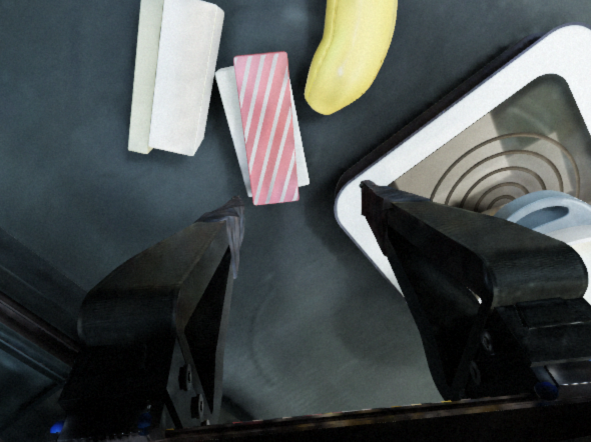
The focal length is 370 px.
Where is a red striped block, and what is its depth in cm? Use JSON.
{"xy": [277, 141], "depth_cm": 18.4}
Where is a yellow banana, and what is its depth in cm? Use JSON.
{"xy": [343, 73], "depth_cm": 17.5}
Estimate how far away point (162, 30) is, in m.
0.158
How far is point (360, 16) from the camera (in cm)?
16.5
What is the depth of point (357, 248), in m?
0.253
